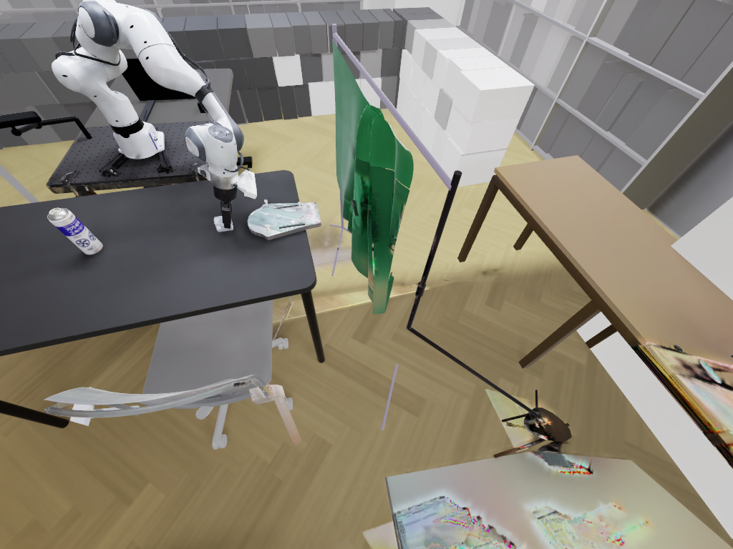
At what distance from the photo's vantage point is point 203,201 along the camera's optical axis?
4.209 ft

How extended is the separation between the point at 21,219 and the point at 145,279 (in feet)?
2.105

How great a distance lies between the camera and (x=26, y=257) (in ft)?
3.538

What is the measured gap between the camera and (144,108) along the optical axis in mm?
1690

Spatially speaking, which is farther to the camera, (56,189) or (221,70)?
(221,70)

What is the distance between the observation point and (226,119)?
1.012m

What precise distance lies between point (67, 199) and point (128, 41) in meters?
0.746

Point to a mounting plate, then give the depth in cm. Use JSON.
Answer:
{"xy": [298, 218], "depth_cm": 120.9}

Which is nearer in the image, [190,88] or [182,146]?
[190,88]

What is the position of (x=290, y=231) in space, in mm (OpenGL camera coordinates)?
(-293, 163, -1177)

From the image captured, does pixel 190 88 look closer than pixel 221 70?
Yes

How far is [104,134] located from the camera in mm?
1518

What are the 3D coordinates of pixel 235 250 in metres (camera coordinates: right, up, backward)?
(-0.484, 0.088, -1.130)

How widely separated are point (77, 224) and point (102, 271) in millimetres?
165

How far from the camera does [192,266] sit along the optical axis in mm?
1080

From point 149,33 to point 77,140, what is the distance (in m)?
0.993

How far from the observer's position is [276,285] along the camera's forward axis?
41.09 inches

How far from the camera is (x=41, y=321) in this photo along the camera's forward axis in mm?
937
